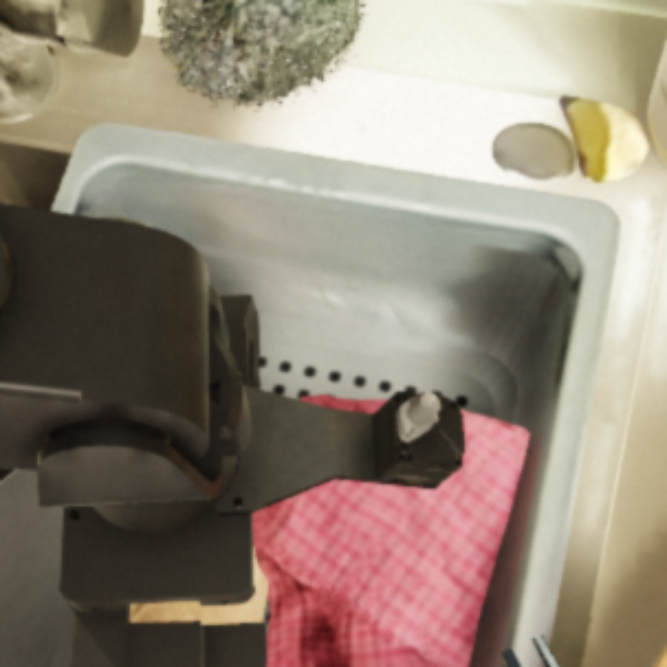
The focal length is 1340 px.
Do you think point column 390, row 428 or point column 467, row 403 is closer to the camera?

point column 390, row 428

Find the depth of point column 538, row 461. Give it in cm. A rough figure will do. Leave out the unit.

52

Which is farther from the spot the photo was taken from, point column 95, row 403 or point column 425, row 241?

point column 425, row 241

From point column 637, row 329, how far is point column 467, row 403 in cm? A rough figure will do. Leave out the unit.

11

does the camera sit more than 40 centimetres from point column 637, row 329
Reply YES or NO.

YES

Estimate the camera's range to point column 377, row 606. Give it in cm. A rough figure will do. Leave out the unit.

57

